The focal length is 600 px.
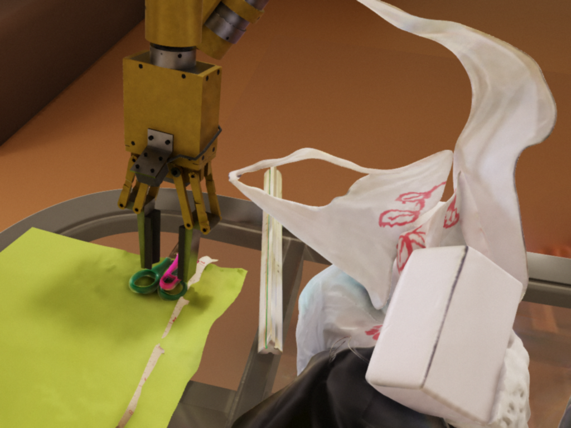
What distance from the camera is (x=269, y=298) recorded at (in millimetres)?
660

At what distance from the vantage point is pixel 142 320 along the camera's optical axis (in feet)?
2.102

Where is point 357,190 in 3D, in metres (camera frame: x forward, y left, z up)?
(0.556, -0.067, 0.022)

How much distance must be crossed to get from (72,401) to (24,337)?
10.0cm

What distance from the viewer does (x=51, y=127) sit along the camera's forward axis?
2.336 meters

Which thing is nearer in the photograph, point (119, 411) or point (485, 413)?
point (485, 413)

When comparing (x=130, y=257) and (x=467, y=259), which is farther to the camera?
(x=130, y=257)

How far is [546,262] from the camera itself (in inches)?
30.18

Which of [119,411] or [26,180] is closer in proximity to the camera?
[119,411]

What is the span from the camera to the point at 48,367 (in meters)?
0.587

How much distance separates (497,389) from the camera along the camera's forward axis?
1.470ft

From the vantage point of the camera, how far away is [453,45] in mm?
545

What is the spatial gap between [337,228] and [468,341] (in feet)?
0.529

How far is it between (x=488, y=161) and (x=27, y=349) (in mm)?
489

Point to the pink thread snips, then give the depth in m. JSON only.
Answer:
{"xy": [175, 281], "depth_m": 0.673}

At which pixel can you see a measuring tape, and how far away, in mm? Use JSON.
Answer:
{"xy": [124, 421], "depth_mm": 543}

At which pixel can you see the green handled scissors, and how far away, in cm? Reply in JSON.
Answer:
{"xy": [161, 268], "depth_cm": 69.8}

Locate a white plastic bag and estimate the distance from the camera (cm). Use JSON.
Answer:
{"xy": [504, 126], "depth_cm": 55.5}

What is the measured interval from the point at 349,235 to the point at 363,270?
37 millimetres

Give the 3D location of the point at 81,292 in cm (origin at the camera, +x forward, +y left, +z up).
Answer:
(66.7, 22.9, -8.8)

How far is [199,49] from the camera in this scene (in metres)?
0.752

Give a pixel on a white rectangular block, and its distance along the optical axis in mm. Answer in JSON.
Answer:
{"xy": [440, 296], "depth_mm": 441}

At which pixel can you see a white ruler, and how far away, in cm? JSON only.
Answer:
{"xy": [268, 334], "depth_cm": 61.9}
